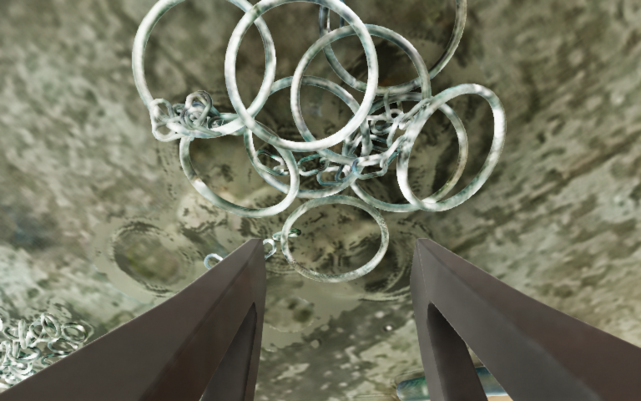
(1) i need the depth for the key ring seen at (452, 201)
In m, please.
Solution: It's 0.082 meters away.
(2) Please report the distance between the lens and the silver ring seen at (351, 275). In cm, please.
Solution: Somewhere near 10.0 centimeters.
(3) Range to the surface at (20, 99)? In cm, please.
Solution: Close to 8.0 centimeters.
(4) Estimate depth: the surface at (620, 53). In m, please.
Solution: 0.074 meters.
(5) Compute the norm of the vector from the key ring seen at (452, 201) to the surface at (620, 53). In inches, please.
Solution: I'd say 1.7 inches.
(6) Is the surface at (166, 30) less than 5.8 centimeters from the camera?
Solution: no
